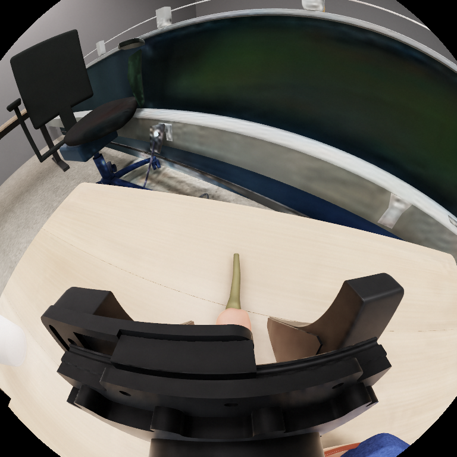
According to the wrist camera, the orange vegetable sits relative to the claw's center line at 0.001m up.
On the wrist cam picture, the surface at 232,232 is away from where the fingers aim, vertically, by 0.031m up.
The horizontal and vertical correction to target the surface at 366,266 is 0.176m to the right and 0.007m up.
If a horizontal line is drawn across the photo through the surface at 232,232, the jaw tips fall below it.
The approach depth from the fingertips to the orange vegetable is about 0.011m.
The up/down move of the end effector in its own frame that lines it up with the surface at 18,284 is 0.030m down.
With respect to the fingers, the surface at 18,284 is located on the left.
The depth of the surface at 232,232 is 0.243m.
